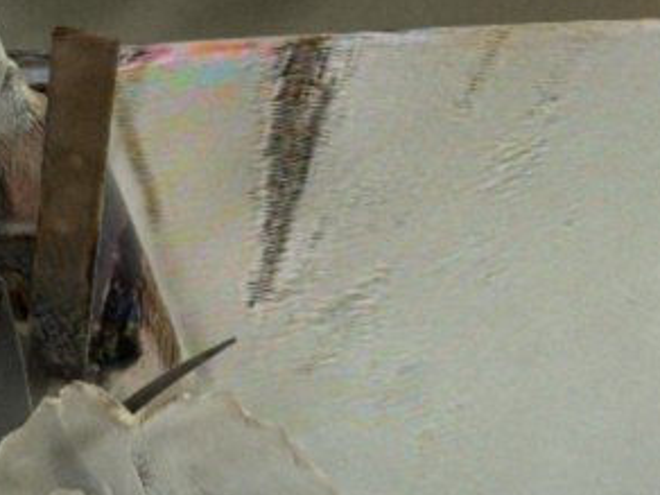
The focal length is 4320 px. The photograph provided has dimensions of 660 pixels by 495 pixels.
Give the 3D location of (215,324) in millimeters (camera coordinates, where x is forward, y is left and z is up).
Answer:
(1596, 42, -28)

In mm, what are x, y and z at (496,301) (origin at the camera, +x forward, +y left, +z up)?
(1569, -60, -20)

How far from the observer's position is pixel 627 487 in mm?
1496

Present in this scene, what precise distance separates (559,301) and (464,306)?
0.116 feet

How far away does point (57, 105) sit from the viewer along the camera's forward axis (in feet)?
4.432

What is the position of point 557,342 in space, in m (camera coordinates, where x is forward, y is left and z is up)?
(1.549, -0.081, -0.034)

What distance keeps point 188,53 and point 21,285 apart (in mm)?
264

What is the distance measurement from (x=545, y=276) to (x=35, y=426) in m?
0.346

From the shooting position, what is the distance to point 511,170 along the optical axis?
161.2cm

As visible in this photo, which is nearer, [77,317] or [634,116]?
[77,317]

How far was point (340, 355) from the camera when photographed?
1.570m

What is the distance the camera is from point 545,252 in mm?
1580

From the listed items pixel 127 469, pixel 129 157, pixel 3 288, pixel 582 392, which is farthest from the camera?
pixel 129 157

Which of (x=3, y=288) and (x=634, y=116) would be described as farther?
(x=634, y=116)

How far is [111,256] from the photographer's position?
4.804ft

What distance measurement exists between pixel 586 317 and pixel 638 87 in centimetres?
11.4

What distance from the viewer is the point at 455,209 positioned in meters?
1.606

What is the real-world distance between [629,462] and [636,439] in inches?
0.40

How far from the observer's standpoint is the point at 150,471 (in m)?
1.240

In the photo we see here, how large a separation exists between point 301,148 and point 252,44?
0.065m

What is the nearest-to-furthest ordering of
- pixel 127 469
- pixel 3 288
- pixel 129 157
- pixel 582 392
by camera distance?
pixel 127 469
pixel 3 288
pixel 582 392
pixel 129 157

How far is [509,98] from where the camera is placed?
5.374 ft
